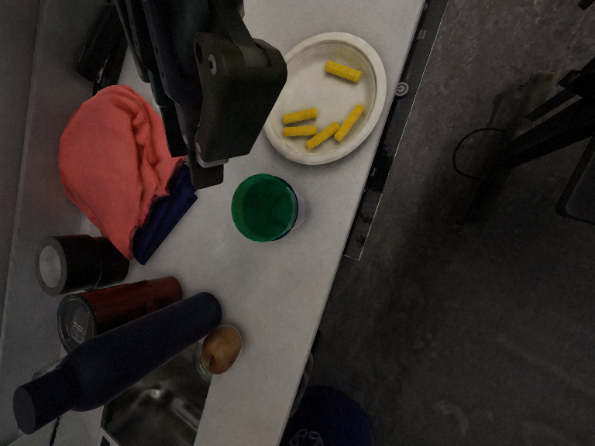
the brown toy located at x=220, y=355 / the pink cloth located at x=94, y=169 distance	41.4 centimeters
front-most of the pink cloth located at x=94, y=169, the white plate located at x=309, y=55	the white plate
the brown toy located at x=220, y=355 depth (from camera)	32.0 centimeters
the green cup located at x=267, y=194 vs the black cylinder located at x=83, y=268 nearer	the green cup
